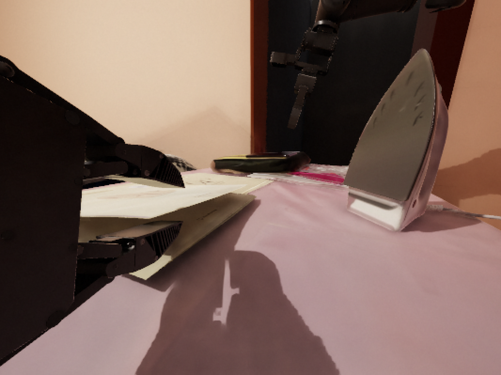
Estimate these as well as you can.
The clothes iron at pixel column 376, row 189 within 0.2 m of the fingers' ends? Write 1 for yes and 0 for no. -> 0
